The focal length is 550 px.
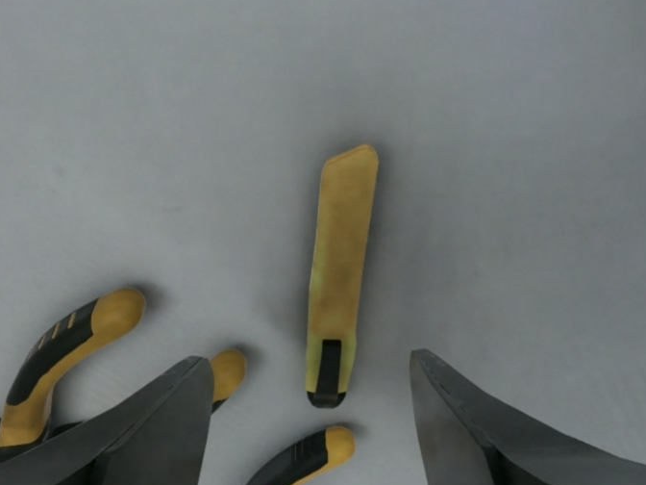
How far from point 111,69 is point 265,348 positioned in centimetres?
9.9

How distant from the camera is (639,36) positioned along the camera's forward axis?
121 mm

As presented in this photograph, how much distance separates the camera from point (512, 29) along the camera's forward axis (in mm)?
120

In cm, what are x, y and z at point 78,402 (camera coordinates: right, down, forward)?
(-8.8, 5.8, 20.2)

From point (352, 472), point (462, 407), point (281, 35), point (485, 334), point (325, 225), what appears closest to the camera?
point (462, 407)

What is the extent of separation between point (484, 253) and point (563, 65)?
0.185 feet

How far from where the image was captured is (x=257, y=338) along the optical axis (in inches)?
7.14

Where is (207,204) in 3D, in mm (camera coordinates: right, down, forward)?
(-31, -10, 149)

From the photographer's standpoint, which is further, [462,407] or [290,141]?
[290,141]

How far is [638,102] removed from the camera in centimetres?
13.1

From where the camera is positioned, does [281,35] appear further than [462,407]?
Yes

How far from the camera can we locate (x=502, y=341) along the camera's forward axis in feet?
0.601

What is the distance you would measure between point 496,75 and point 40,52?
0.103m

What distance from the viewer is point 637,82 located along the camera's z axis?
128mm

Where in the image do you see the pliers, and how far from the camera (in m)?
(32, 396), 0.175 m

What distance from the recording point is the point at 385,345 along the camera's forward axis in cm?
18.4

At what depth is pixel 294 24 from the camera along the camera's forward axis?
12.0cm

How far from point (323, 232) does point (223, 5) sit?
5.9 centimetres
